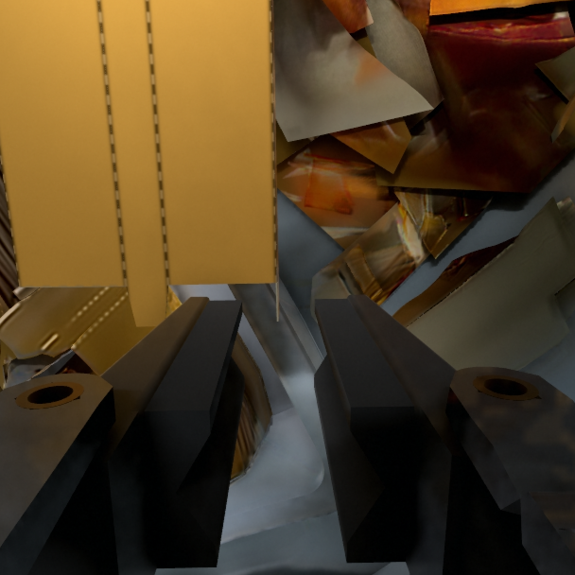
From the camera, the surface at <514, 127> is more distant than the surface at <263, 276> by 126 mm.
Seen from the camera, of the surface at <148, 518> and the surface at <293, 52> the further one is the surface at <293, 52>.
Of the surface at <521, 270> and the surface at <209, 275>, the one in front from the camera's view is the surface at <209, 275>.
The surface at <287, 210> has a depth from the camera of 295 mm.
